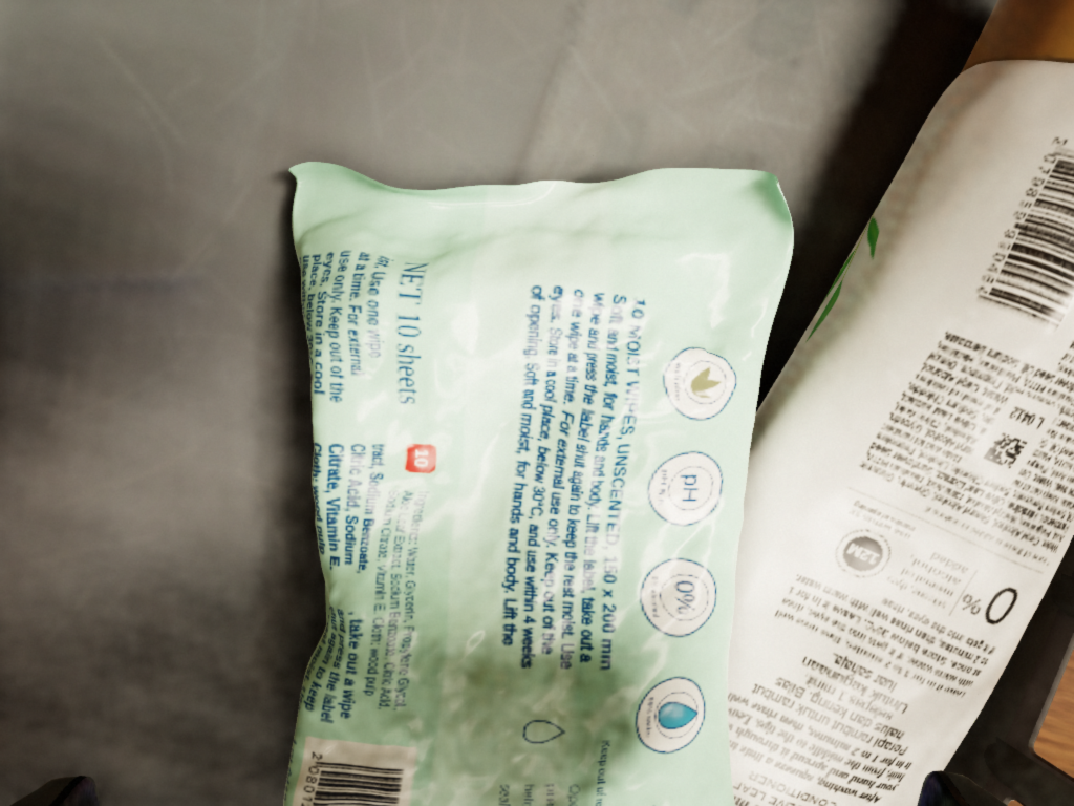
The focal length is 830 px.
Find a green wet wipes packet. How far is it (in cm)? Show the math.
Position in the image: (605, 423)
Opposite edges: (311, 483), (745, 487)
Span in the image = sqrt((745 - 311)**2 + (487 - 483)**2) = 434 px
True span ~ 6.9 cm
Depth = focal length * true span / span in the image = 830 * 6.9 / 434 = 13.2 cm
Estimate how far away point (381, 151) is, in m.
0.14
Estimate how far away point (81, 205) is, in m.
0.14
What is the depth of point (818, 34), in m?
0.16
